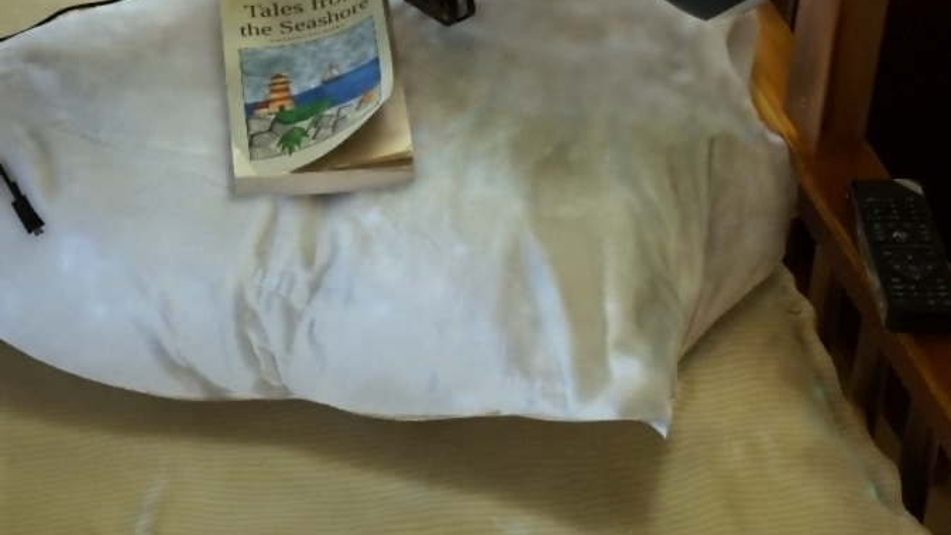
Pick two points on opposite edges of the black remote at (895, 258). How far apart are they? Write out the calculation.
Actual size: about 5.9 cm
Endpoints: (865, 268), (941, 244)
Size in the image = sqrt((941 - 865)^2 + (268 - 244)^2) = 80 px
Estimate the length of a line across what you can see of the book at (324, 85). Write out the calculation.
Actual size: about 12.4 cm
Endpoints: (227, 98), (400, 75)
Size in the image = sqrt((400 - 227)^2 + (98 - 75)^2) = 175 px
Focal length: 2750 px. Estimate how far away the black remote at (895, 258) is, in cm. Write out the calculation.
Distance from the camera = focal length * actual size / size in the image = 2750 * 5.9 / 80 = 202.8 cm
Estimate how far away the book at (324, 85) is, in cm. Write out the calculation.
Distance from the camera = focal length * actual size / size in the image = 2750 * 12.4 / 175 = 194.9 cm
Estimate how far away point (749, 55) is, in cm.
215.8
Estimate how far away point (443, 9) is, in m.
2.001
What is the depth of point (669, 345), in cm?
186.4
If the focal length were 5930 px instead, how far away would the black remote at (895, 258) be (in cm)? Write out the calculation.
Distance from the camera = focal length * actual size / size in the image = 5930 * 5.9 / 80 = 437.3 cm
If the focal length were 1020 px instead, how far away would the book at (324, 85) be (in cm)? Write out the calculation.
Distance from the camera = focal length * actual size / size in the image = 1020 * 12.4 / 175 = 72.3 cm
